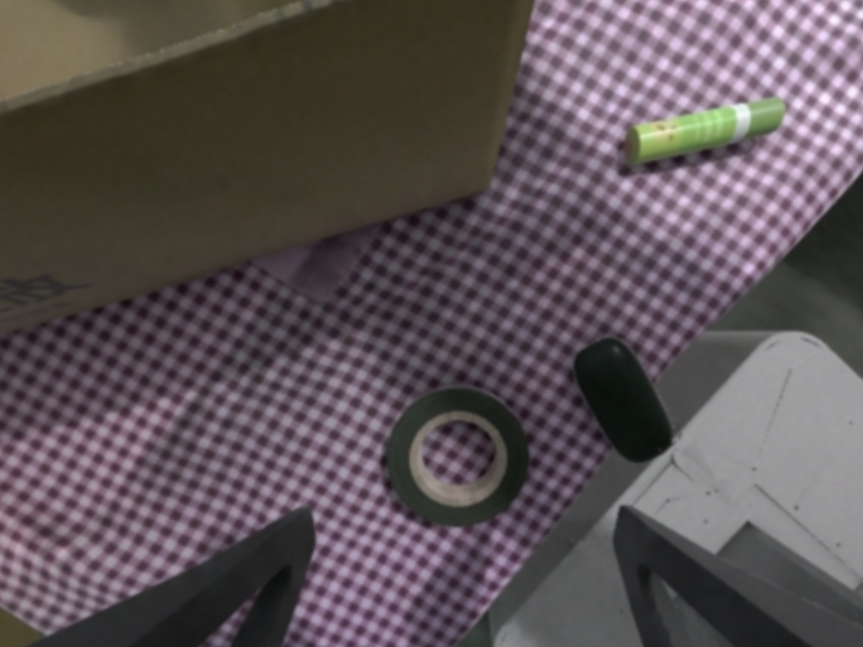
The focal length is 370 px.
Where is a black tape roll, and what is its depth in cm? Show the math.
Location: (450, 509)
Endpoints: (387, 456), (529, 456)
Apparent size = 529 - 387 = 142 px
Physical size ~ 6.3 cm
Distance = focal length * physical size / apparent size = 370 * 6.3 / 142 = 16.4 cm
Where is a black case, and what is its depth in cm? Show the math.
Location: (600, 362)
Endpoints: (590, 343), (656, 458)
Apparent size = sqrt((656 - 590)**2 + (458 - 343)**2) = 133 px
Physical size ~ 6.1 cm
Distance = focal length * physical size / apparent size = 370 * 6.1 / 133 = 17.0 cm
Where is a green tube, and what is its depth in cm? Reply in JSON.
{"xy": [764, 124], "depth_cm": 15.3}
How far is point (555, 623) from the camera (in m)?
0.402
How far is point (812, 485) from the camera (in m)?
0.393
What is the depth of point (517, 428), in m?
0.161
